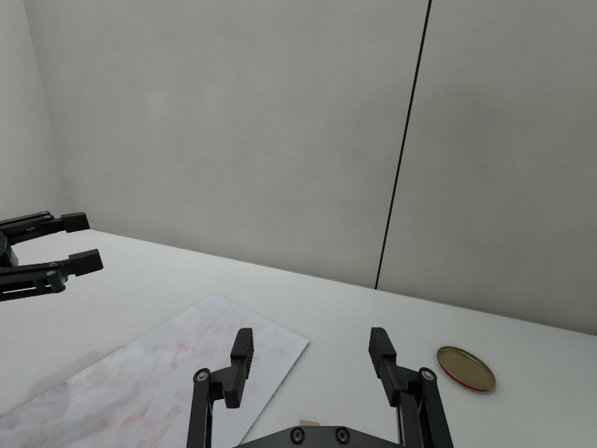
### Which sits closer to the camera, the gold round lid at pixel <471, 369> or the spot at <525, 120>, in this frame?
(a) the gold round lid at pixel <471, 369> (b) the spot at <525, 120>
(a)

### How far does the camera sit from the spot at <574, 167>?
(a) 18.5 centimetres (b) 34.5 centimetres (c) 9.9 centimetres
(b)

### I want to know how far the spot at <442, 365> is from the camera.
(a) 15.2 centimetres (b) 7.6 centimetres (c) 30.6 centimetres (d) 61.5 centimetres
(c)

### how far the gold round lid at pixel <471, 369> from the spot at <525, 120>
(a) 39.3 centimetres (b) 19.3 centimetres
(a)

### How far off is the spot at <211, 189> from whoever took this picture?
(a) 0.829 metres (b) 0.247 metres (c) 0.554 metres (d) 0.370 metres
(c)

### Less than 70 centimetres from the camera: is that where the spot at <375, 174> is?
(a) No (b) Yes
(b)

